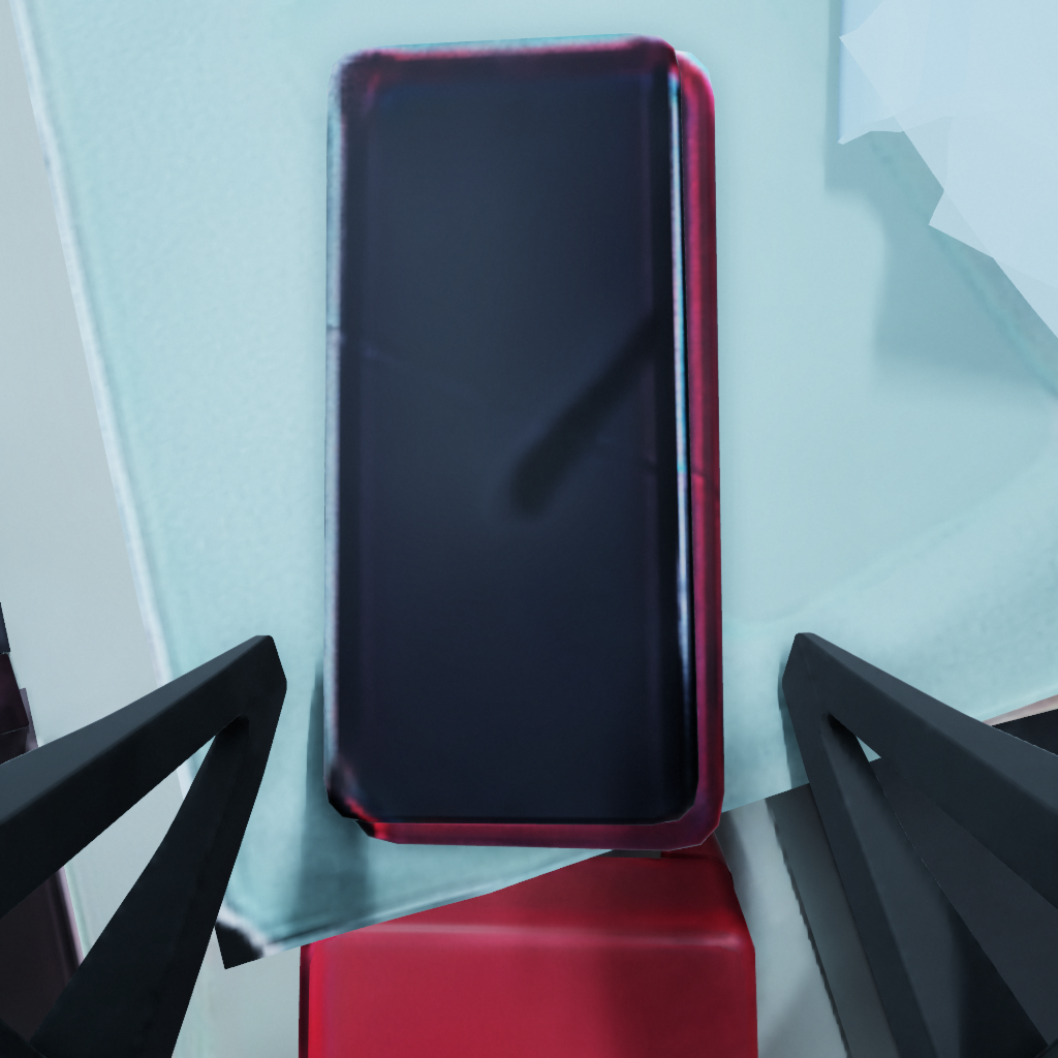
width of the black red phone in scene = 8.4 cm
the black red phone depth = 11.8 cm
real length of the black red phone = 17.1 cm
